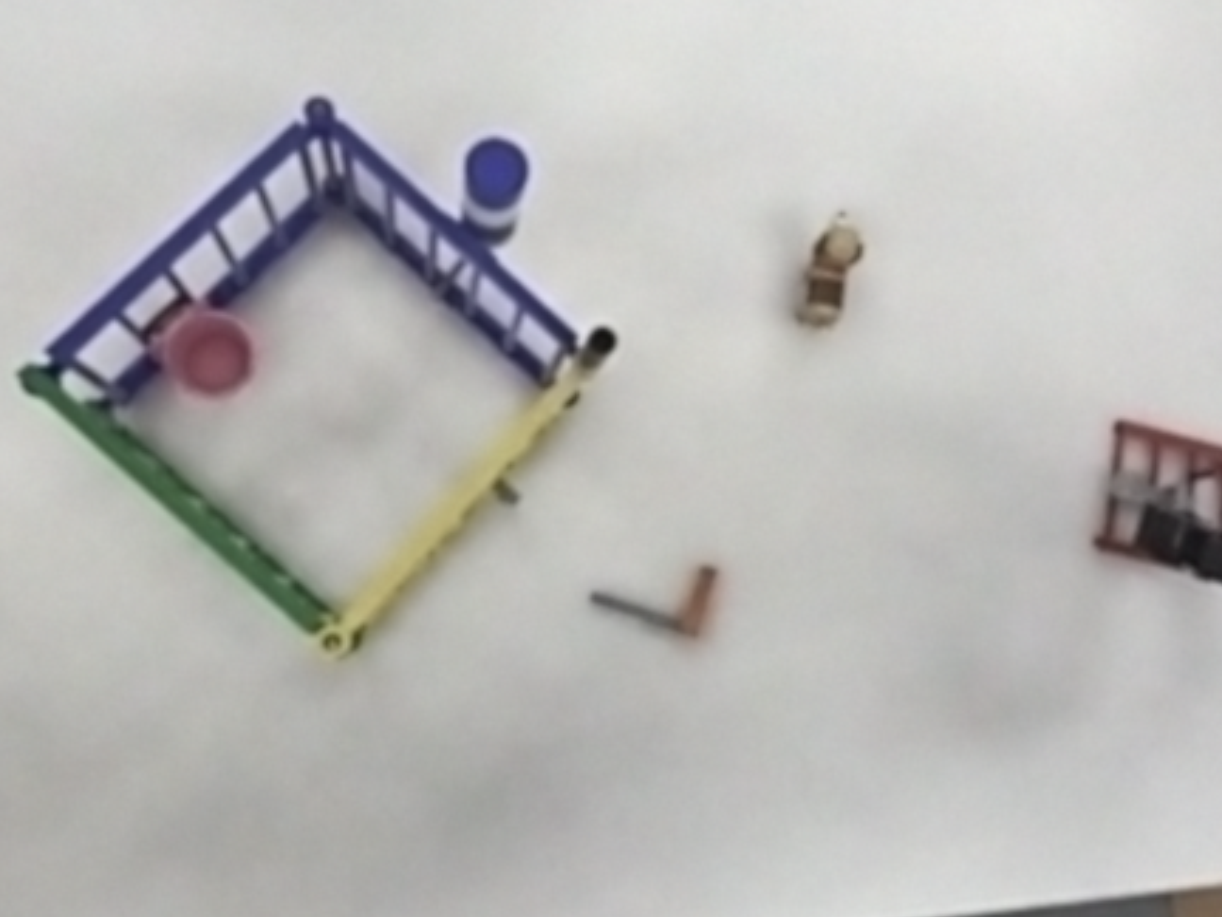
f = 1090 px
Nearer to camera: the panel located at (236, 556), or the red barred panel located at (1175, 499)? Return JSON.
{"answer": "panel"}

Tell me the width of the bowl in the real world. Use cm. Return JSON.
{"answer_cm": 5.7}

Which one is closer up, the bottle or the puppy? Return JSON.
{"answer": "bottle"}

Quick check: how far is the gate located at (454, 508) from the bottle located at (496, 171), in cm? Return JSON.
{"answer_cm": 14.6}

